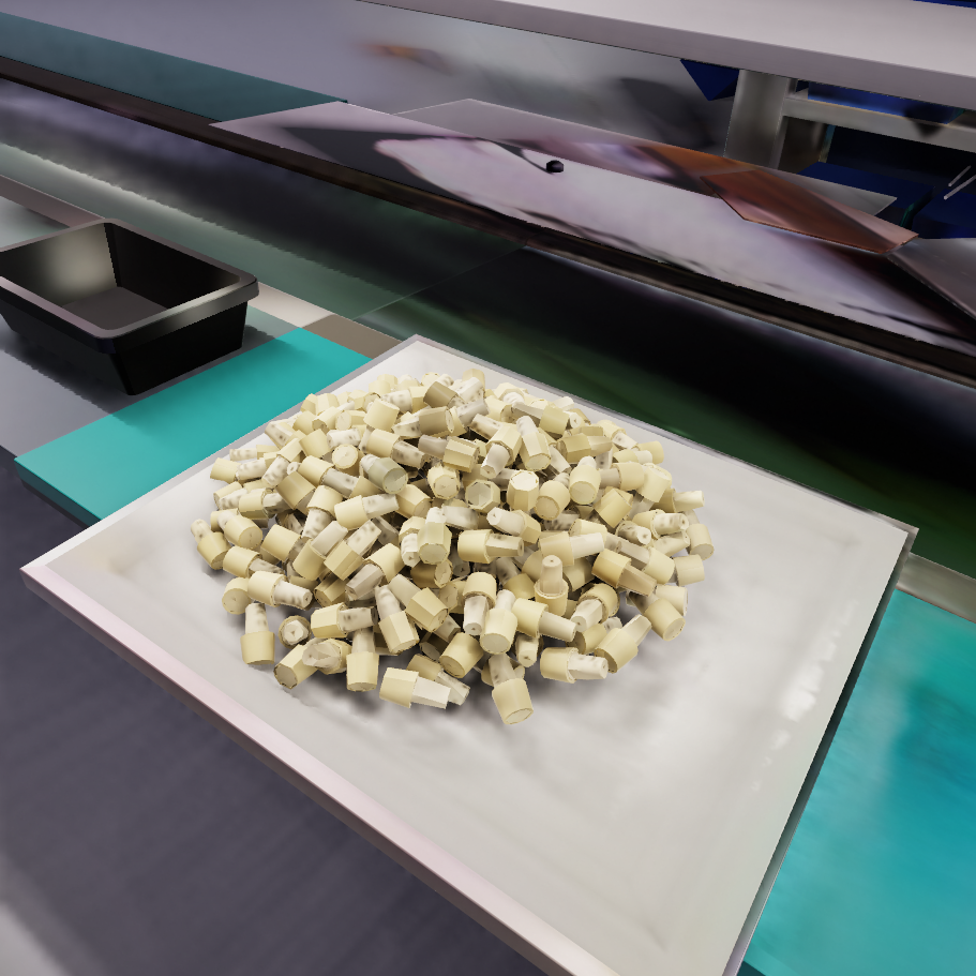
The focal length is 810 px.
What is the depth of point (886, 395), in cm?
89.7
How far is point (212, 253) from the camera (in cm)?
109.4
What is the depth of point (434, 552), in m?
0.500
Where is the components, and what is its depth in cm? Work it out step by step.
Pixel: (416, 543)
Endpoints: (367, 521), (372, 689)
Size in the image = √((372 - 367)² + (689 - 521)²) = 168 px
Real size ≈ 10.5 cm
Distance = focal length · real size / size in the image = 810 · 10.5 / 168 = 50.6 cm
